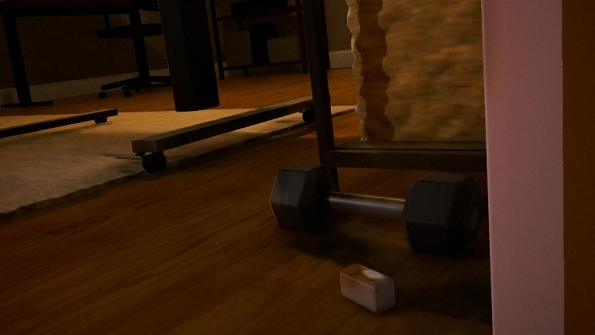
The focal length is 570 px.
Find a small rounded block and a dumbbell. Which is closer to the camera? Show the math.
Small rounded block: pixel (360, 278), depth: about 49.4 cm
Dumbbell: pixel (452, 226), depth: about 55.5 cm
Compare the depths: 49.4 < 55.5
Answer: small rounded block
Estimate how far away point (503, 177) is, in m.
0.19
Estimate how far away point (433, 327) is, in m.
0.45
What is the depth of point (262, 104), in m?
2.41
